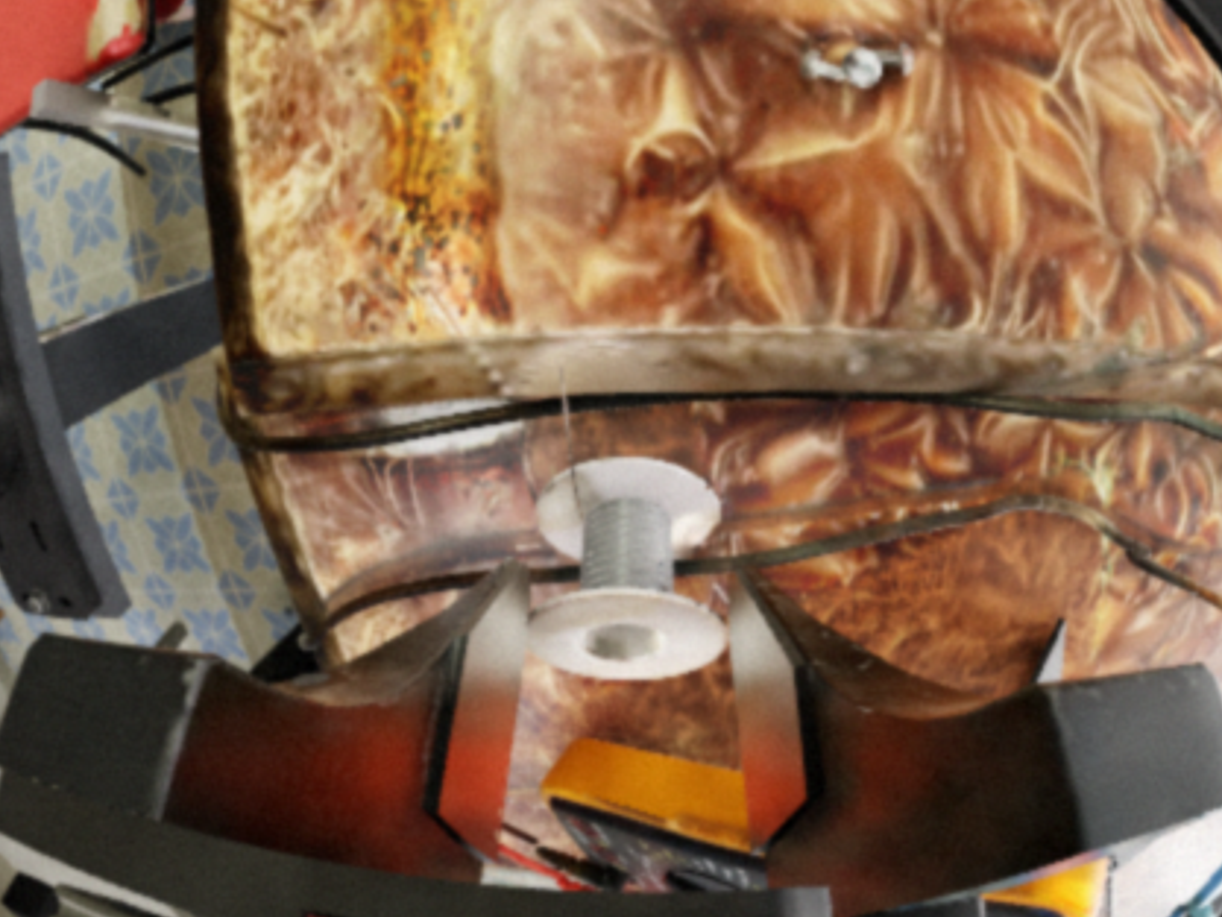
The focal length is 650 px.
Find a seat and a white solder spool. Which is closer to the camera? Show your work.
Seat: at (89, 10), depth ≈ 33.3 cm
White solder spool: at (666, 517), depth ≈ 16.9 cm
Depths: 16.9 < 33.3
Answer: white solder spool
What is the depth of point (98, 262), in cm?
108.4
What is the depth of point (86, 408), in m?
0.231
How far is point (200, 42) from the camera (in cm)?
11.7
